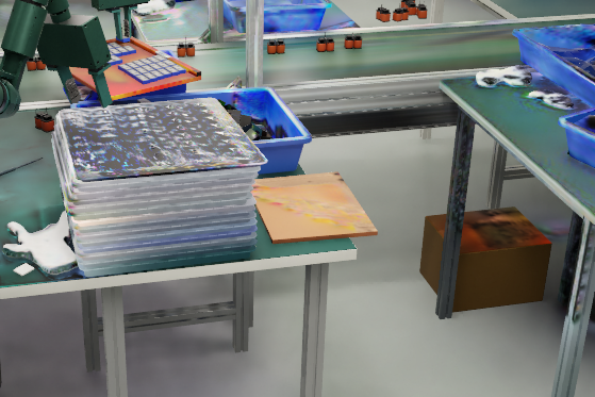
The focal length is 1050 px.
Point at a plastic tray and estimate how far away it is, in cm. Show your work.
Location: (93, 133)
Opposite edges: (67, 146), (242, 130)
Size in the image = sqrt((242 - 67)^2 + (146 - 130)^2) = 176 px
Physical size: about 35.0 cm
Distance from the camera = focal length * physical size / size in the image = 1050 * 35.0 / 176 = 208.8 cm
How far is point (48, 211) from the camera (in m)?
2.29
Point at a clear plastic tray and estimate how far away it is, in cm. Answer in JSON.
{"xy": [226, 242], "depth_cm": 208.5}
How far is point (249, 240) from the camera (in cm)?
209.8
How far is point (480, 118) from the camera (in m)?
2.82
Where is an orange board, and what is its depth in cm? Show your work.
Location: (283, 201)
Opposite edges: (257, 212), (359, 203)
Size in the image = sqrt((359 - 257)^2 + (212 - 203)^2) = 102 px
Physical size: about 23.0 cm
Distance from the camera = focal length * physical size / size in the image = 1050 * 23.0 / 102 = 236.8 cm
